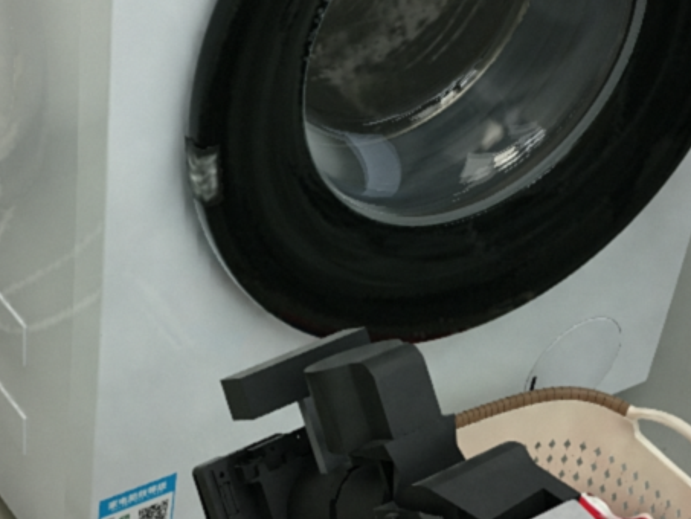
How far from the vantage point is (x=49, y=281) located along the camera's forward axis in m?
1.32

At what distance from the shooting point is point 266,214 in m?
1.27

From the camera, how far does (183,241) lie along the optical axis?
1.27 m

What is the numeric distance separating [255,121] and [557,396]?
0.43 meters

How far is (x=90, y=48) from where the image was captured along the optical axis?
1162 millimetres

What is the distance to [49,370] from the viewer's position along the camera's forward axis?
4.491 feet

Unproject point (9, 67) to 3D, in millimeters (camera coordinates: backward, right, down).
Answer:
(-1279, -232, -132)

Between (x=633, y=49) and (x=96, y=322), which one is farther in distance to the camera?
(x=633, y=49)

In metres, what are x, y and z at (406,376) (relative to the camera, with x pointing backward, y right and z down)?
(-1.002, 0.033, 0.063)

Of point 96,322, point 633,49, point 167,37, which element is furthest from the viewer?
point 633,49

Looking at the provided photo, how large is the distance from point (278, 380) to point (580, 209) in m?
0.46

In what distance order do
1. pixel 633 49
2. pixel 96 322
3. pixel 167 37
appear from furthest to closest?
pixel 633 49, pixel 96 322, pixel 167 37

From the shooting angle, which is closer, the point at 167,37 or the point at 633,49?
the point at 167,37

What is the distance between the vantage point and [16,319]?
4.564 feet

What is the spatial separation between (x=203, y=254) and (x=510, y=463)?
376mm

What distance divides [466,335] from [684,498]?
217 millimetres

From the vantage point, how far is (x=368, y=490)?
3.361ft

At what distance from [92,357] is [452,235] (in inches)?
11.54

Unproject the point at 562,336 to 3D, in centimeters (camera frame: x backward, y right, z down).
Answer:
(-160.9, 18.7, 6.7)

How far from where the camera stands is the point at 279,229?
1.28 m

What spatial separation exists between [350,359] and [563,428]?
1.816 ft

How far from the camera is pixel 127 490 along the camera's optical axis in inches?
54.51

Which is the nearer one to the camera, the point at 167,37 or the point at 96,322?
the point at 167,37
